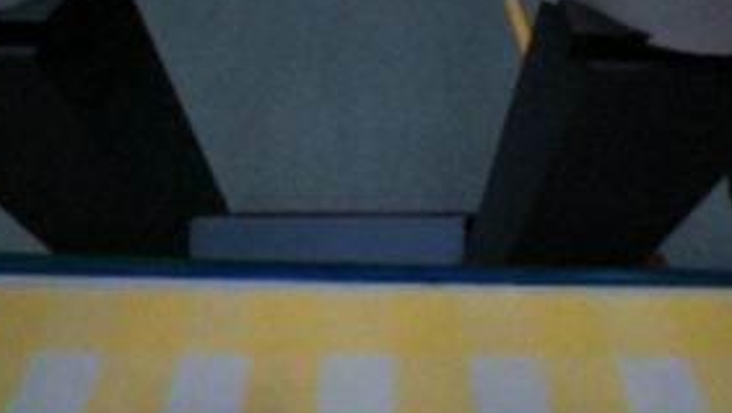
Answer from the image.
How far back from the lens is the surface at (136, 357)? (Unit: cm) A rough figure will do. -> Its depth is about 16 centimetres.
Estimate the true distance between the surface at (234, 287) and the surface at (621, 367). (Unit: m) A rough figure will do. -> The distance is about 0.15 metres.
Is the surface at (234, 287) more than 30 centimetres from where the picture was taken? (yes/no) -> No.
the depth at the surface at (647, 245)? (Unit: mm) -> 412 millimetres from the camera.
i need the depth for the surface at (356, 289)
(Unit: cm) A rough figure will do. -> The surface at (356, 289) sits about 17 centimetres away.
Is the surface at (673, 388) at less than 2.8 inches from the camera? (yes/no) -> No.
